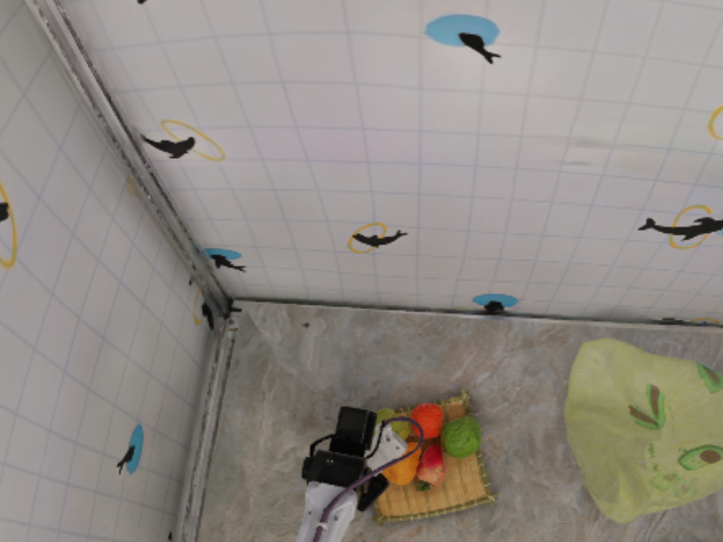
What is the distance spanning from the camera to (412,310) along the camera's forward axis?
1.251m

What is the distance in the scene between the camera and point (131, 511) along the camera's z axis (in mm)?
897

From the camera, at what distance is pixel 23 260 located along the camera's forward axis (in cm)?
62.8

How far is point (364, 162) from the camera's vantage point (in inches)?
33.00

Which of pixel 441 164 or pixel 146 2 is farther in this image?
pixel 441 164

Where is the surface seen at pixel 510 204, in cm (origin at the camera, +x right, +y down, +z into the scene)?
(22.3, -10.0, 88.7)

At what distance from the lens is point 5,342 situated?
0.599 meters

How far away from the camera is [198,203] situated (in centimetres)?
96.9

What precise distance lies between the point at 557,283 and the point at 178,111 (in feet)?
2.375

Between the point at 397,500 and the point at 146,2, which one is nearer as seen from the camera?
the point at 146,2

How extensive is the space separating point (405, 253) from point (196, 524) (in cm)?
64.0

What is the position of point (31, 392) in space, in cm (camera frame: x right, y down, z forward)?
(-40.1, 14.5, 64.7)

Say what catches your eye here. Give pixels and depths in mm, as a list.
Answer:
- yellow-green bag (630, 449): 1024 mm

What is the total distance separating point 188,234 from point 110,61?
398 millimetres

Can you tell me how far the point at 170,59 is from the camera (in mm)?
688

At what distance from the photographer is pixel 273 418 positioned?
112.0 centimetres

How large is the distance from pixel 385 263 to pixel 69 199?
56.8 centimetres
